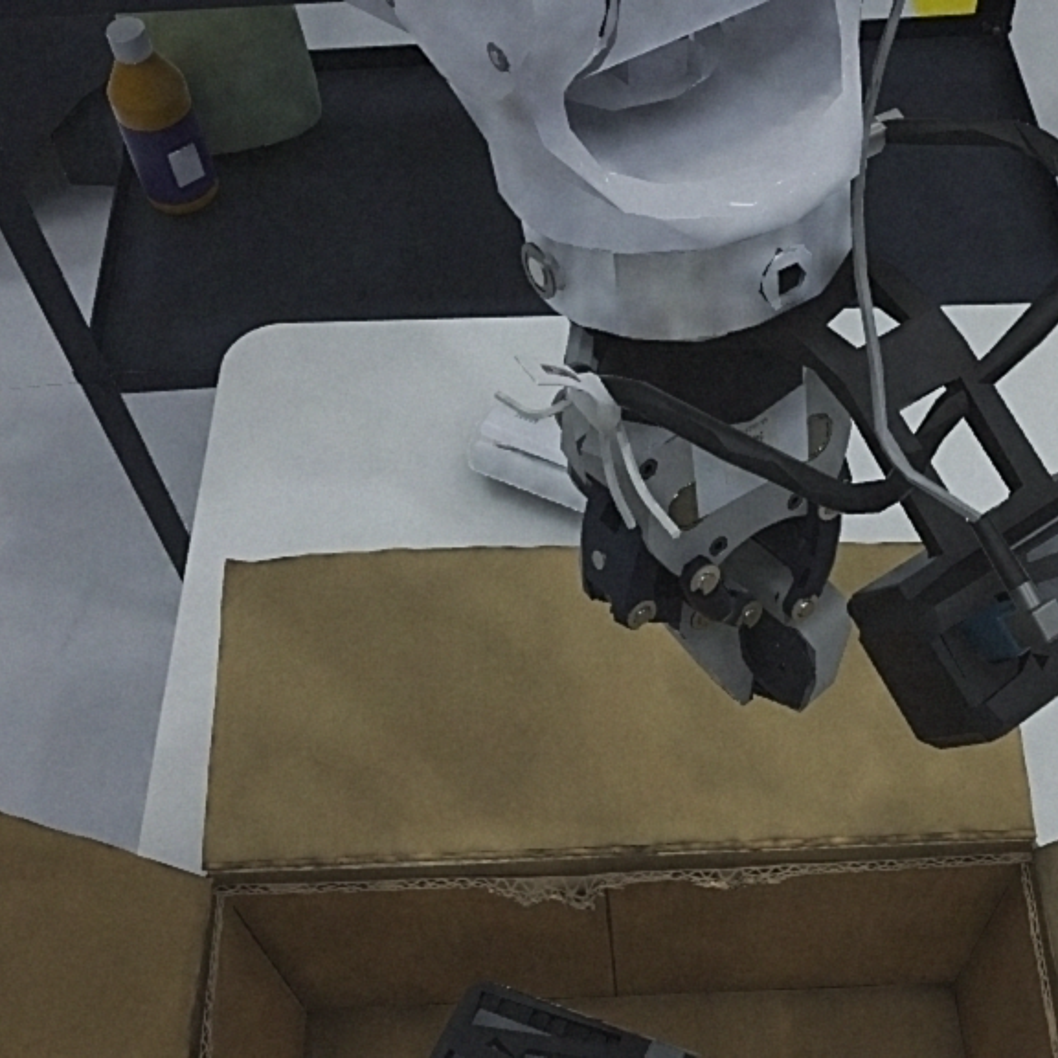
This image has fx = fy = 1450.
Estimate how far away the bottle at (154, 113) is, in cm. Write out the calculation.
Physical size ≈ 16.9 cm
Opposite edges: (120, 18), (190, 210)
Apparent size = √((190 - 120)² + (210 - 18)²) = 204 px
Distance from the camera = focal length × physical size / apparent size = 1450 × 16.9 / 204 = 120.1 cm
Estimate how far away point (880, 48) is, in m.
0.336
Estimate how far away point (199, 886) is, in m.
0.523
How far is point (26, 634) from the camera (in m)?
1.444
